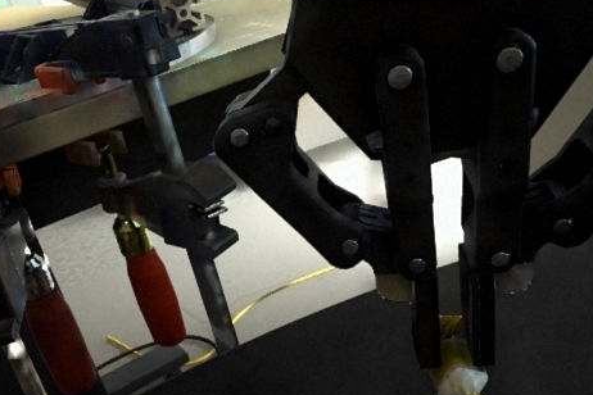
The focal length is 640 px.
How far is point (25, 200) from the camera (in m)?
0.428
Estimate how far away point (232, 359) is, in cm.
28.0
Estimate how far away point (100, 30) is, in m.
0.312
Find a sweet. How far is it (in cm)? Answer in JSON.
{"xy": [457, 387], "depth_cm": 20.5}
